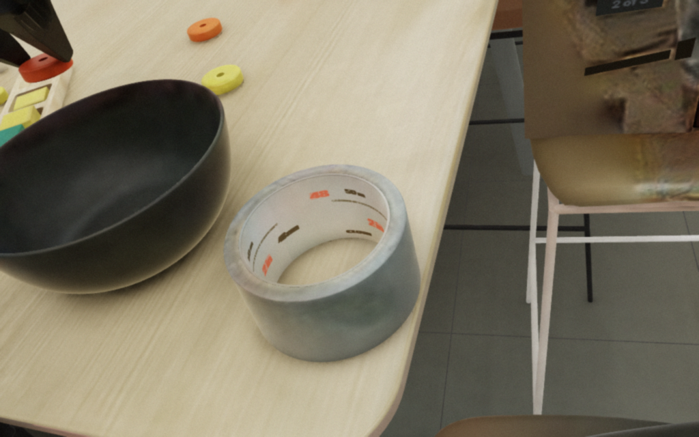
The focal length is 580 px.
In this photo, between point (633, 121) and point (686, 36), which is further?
point (633, 121)

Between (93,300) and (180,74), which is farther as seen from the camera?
(180,74)

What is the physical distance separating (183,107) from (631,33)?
0.517m

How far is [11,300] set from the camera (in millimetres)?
377

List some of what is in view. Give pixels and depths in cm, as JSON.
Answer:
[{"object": "black bowl", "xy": [63, 223], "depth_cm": 41.1}, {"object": "tape roll", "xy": [281, 220], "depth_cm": 32.3}, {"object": "yellow ring", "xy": [219, 76], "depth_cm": 53.0}, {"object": "orange ring", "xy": [203, 29], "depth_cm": 61.6}, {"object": "seat", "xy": [633, 176], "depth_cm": 67.9}]

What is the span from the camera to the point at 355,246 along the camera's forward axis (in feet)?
1.117

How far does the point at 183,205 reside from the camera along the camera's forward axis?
31.8cm

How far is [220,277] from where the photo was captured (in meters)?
0.348

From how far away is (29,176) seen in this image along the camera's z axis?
40.5cm

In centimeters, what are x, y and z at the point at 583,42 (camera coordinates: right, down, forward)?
(27.4, -20.5, 67.9)

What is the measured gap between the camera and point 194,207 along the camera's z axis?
12.86 inches

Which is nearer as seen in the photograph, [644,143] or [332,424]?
[332,424]

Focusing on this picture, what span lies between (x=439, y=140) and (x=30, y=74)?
293 mm

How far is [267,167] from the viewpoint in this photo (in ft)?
1.379

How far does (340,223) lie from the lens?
33.8cm

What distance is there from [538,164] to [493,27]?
1.360 feet

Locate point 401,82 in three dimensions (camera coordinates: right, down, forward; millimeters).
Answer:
(41, -109, 465)

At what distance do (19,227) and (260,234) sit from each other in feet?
0.615
